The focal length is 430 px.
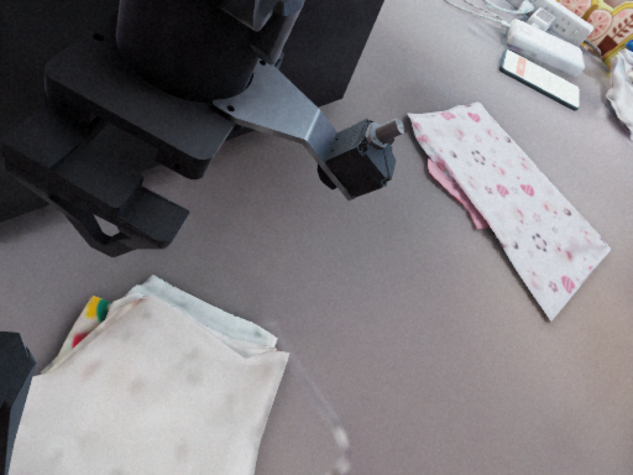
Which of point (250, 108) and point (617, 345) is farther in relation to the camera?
point (617, 345)

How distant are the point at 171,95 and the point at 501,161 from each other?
56.0 cm

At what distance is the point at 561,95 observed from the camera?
0.750 metres

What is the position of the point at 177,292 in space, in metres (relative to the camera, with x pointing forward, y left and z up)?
(0.383, 0.124, -0.049)

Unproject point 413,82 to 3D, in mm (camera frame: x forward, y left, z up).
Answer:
(679, -153, 245)

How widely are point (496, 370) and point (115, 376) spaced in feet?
1.183

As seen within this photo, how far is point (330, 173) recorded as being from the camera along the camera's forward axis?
0.201 metres

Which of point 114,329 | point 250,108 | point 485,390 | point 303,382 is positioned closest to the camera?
point 250,108

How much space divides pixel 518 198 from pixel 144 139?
54.9 centimetres

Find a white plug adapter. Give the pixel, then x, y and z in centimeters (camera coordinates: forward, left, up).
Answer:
(540,14), at (86.2, -45.1, 44.8)

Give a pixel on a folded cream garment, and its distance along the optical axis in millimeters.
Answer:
(114, 319), 334 millimeters

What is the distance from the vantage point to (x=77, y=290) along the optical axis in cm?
36.8

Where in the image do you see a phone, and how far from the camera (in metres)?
(516, 69), 0.751 metres

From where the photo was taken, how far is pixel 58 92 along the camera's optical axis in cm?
15.4

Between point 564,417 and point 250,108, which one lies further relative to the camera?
point 564,417

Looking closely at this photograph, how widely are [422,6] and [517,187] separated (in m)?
0.412

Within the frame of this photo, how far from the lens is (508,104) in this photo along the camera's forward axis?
709 mm

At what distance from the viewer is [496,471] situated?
39.0 centimetres

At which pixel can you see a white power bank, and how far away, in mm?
(521, 43), 788 mm

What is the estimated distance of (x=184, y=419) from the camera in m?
0.304

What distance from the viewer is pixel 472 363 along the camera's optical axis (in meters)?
0.443
